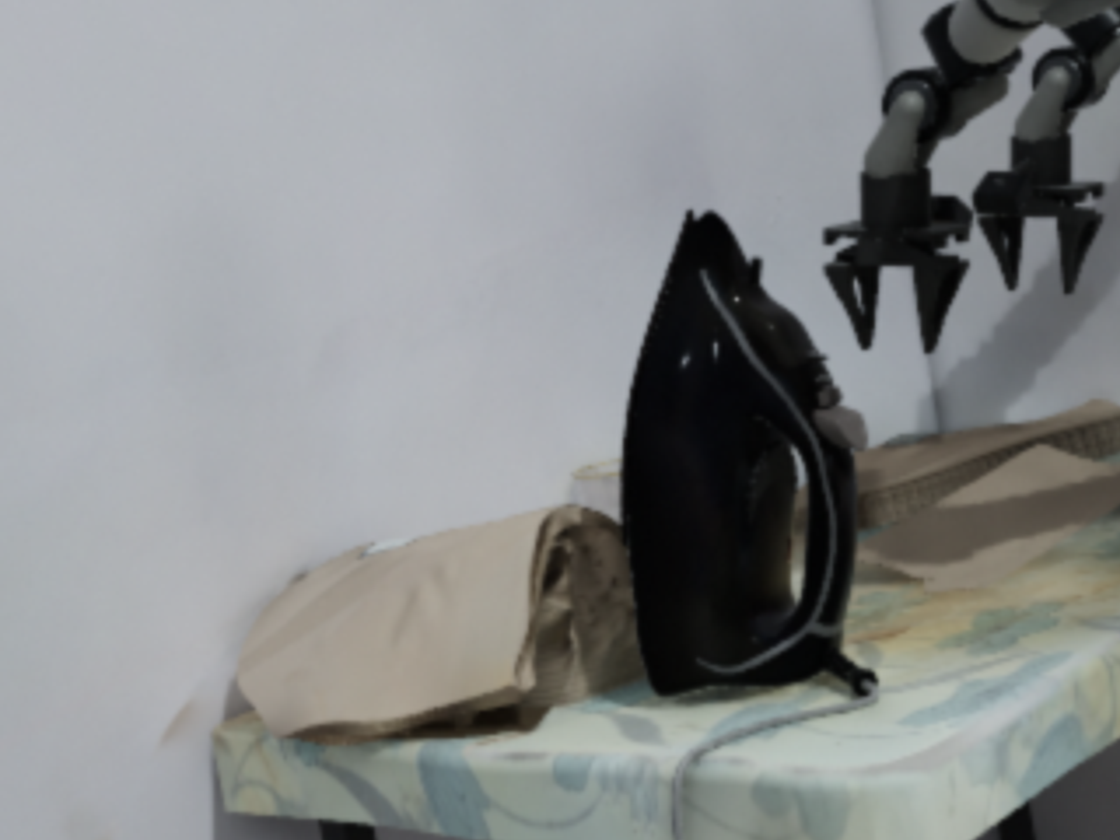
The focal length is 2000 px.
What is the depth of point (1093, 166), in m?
2.154
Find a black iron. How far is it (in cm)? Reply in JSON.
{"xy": [684, 453], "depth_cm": 128.7}
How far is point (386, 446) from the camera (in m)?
1.664
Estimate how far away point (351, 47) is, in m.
1.671
